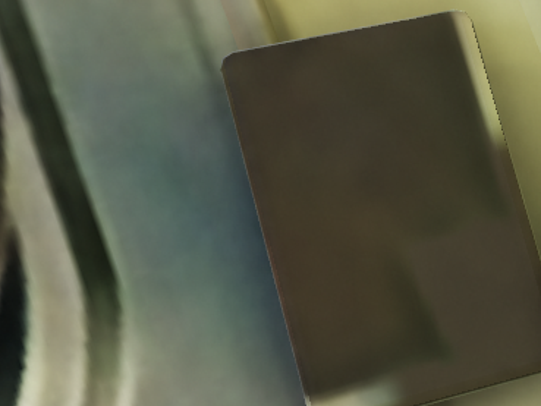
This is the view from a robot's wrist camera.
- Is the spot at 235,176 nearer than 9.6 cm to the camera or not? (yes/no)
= No.
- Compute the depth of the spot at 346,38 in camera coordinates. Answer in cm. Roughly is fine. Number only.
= 22
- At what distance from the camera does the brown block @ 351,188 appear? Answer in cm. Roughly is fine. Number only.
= 21
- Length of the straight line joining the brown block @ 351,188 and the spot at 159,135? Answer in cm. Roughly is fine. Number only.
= 6
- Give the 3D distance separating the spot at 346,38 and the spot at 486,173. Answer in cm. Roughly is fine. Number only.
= 5
